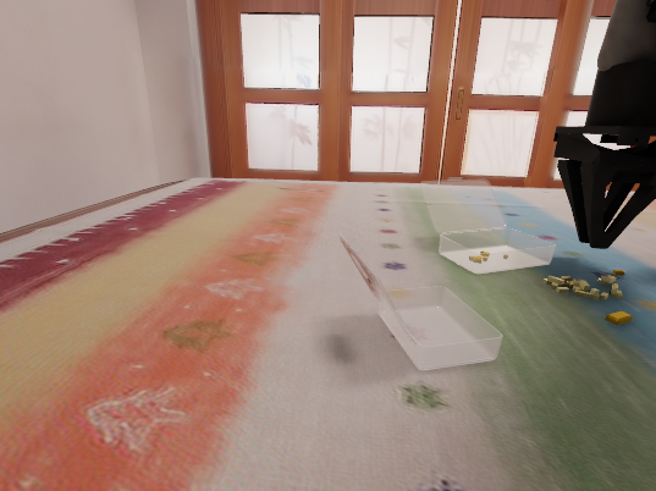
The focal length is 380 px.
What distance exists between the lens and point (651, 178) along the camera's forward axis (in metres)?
0.291

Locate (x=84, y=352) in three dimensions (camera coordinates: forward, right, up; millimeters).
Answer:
(221, -141, -62)

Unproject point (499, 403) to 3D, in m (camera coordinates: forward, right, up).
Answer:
(0.183, 0.085, -0.079)

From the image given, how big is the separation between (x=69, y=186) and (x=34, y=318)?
1.466 m

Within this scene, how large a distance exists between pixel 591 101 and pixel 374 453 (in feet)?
1.067

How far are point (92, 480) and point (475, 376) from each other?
0.595 ft

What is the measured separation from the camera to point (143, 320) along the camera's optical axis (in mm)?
256

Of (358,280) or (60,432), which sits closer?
(60,432)

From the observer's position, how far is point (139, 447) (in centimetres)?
15.7

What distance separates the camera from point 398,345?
231 mm

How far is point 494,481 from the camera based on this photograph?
5.58 inches

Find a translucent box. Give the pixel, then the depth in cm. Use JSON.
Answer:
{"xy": [477, 225], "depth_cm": 41.0}

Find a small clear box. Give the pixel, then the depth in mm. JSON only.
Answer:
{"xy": [469, 337], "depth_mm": 237}

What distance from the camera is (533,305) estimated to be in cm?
28.3

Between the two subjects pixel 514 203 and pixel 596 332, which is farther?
pixel 514 203

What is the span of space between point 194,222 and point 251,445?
38.0 centimetres

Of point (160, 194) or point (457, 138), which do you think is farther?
point (457, 138)

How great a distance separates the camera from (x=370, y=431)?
0.543 ft

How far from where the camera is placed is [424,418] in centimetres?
17.3
